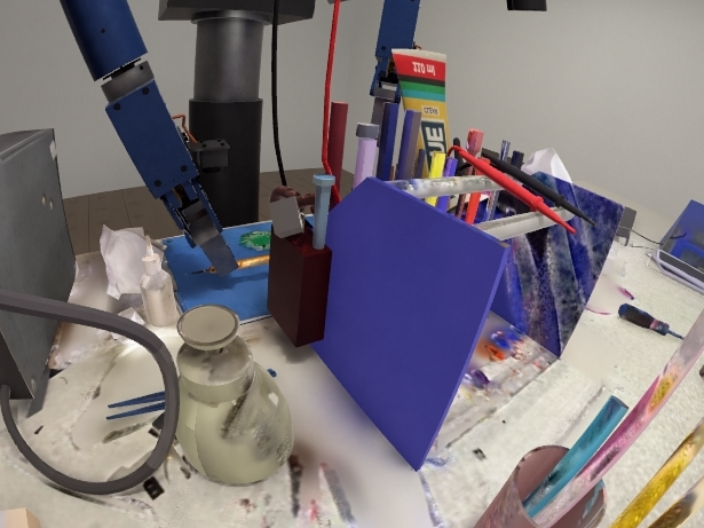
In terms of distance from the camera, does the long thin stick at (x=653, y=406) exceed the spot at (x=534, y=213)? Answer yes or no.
No
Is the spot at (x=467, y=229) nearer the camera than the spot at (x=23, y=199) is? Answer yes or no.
Yes
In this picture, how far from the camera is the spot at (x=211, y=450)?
~16.9 cm
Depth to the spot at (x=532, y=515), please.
~14.4 cm
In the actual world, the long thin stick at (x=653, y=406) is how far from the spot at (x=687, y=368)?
~2.3 cm
